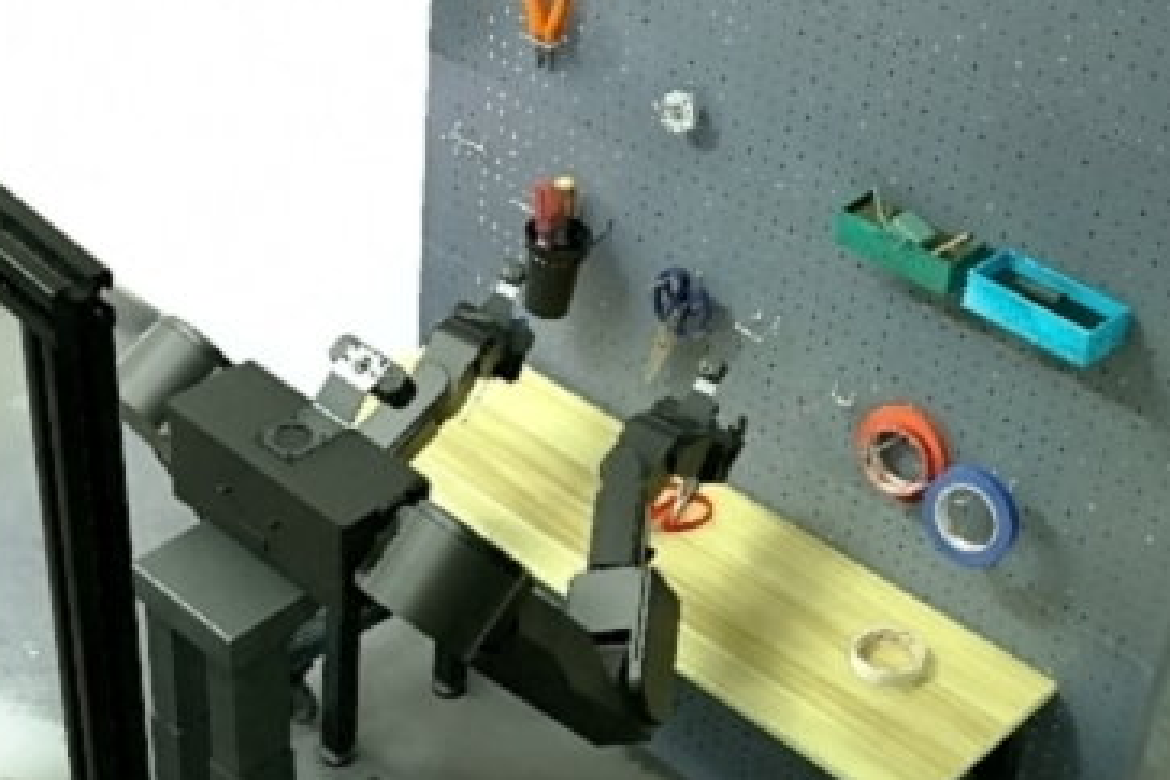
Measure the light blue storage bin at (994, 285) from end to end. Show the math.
Actual size ≈ 16.7 cm
Edge pixels: (972, 270), (1119, 344)
Size in the image = √((1119 − 972)² + (344 − 270)²) = 165 px
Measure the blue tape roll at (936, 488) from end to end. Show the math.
Actual size ≈ 11.5 cm
Edge pixels: (970, 467), (970, 567)
Size in the image = 567 − 467 = 100 px
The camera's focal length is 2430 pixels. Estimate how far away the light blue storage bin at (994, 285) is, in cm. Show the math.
Depth = focal length × actual size / size in the image = 2430 × 16.7 / 165 = 245.9 cm
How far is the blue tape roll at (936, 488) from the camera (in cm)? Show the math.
Depth = focal length × actual size / size in the image = 2430 × 11.5 / 100 = 279.4 cm
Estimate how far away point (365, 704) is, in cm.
363.8
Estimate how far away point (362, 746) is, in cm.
357.0
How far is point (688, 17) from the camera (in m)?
2.755
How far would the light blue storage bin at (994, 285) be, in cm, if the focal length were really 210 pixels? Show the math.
Depth = focal length × actual size / size in the image = 210 × 16.7 / 165 = 21.3 cm
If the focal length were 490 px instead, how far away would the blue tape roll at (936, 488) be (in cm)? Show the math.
Depth = focal length × actual size / size in the image = 490 × 11.5 / 100 = 56.4 cm
